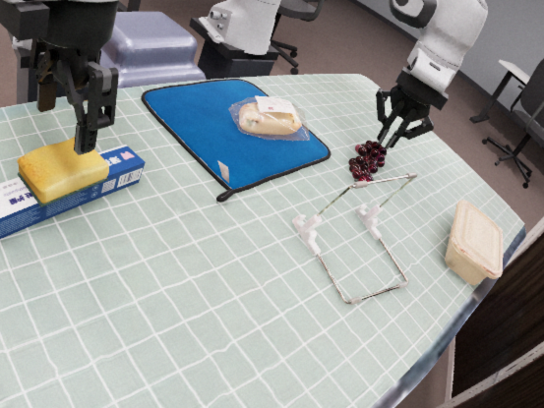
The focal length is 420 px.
Out of the yellow sponge @ x=53, y=165 and the bread @ x=284, y=120, closest to the camera is the yellow sponge.
In this image, the depth of the blue towel @ x=203, y=109 is roughly 30.3 inches.
In camera coordinates, point x=338, y=262 has a depth of 24.4 inches.
Behind point x=250, y=301, at a greater camera distance, sits the beige lidded food container @ x=458, y=257, by 7.8 inches.
Seen from the camera, point x=366, y=251 lies at a depth of 26.2 inches.
Depth comparison of point x=140, y=248 and point x=326, y=107: the farther is point x=326, y=107.
In this image, the depth of point x=45, y=355 is roughly 13.9 inches.
The distance from the camera to point x=123, y=324 comes out to 16.4 inches.
